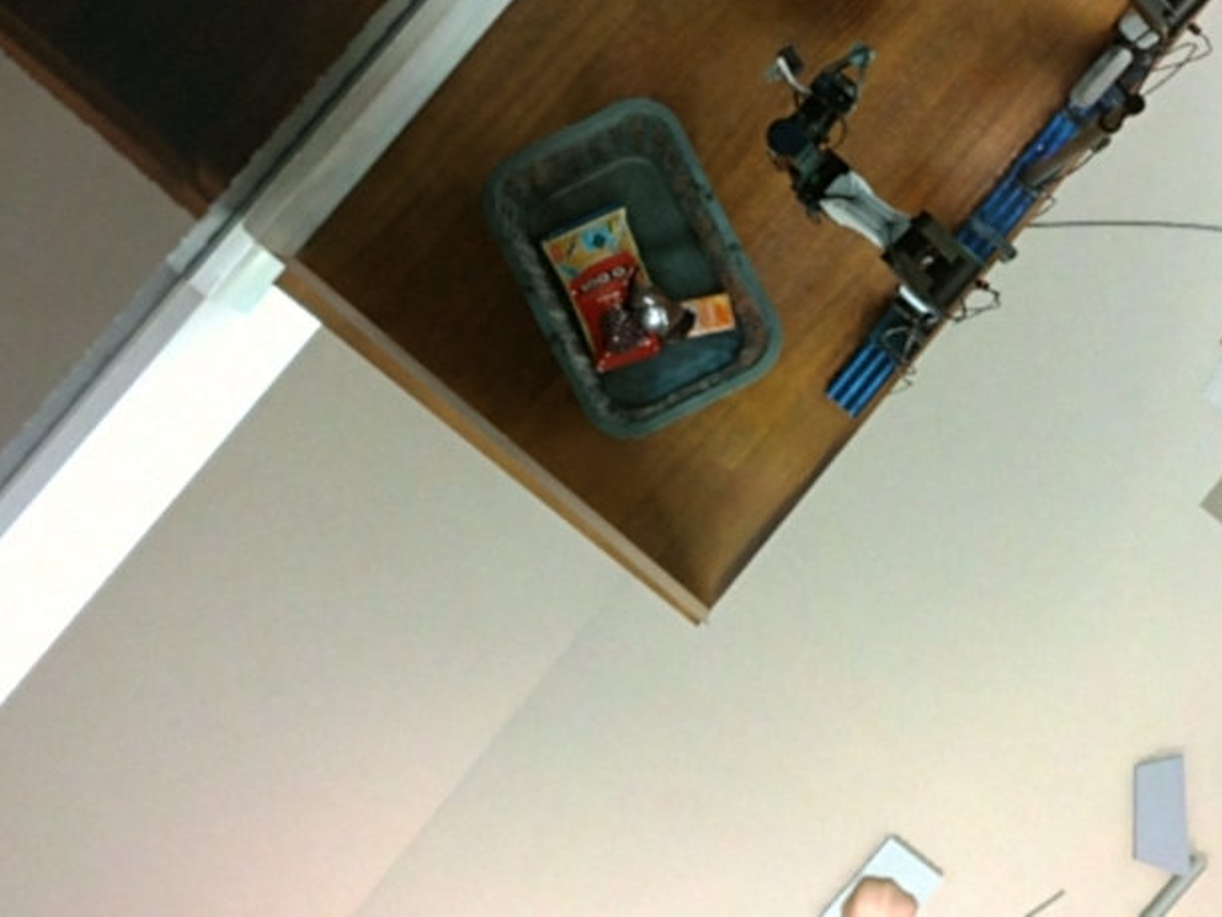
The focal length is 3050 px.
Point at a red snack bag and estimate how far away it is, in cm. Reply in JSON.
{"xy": [613, 324], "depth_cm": 445.8}
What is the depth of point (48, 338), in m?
3.71
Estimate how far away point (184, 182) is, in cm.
374.4
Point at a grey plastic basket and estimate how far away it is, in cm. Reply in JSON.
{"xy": [665, 258], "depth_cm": 453.2}
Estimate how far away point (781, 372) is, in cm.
455.4
